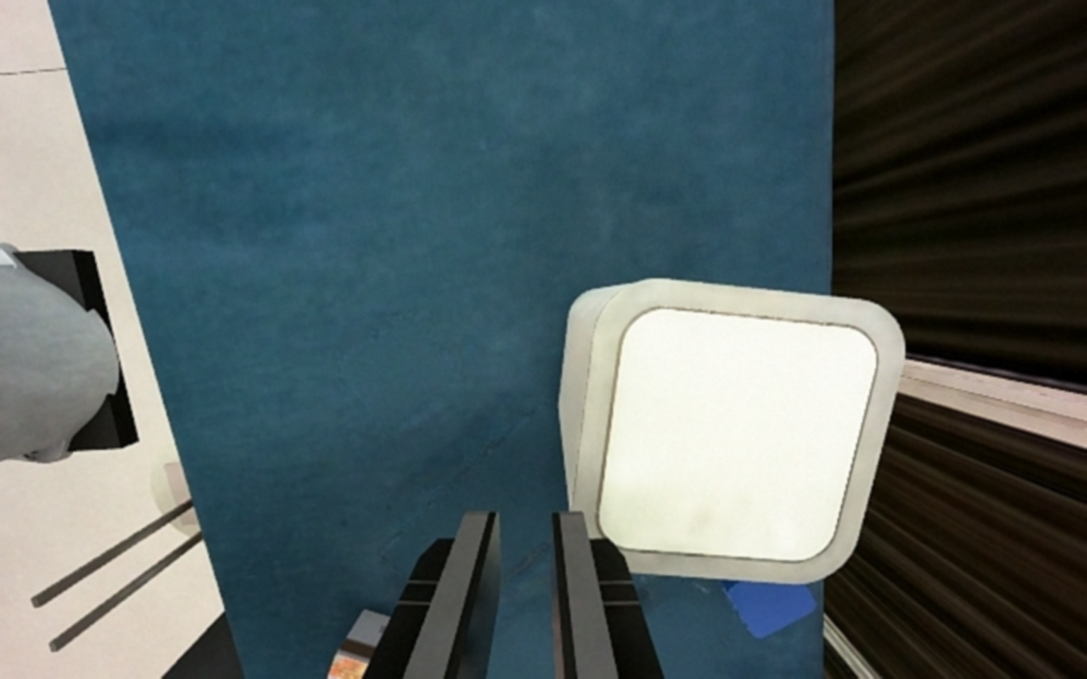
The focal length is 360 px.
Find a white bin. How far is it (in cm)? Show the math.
Location: (681, 450)
Endpoints: (710, 578), (741, 287)
Apparent span = √((741 − 710)² + (578 − 287)²) = 293 px
Actual span ≈ 13.9 cm
Depth = focal length × actual span ÷ apparent span = 360 × 13.9 ÷ 293 = 17.1 cm
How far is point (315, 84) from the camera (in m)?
0.283
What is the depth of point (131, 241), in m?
0.298
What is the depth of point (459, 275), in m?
0.309
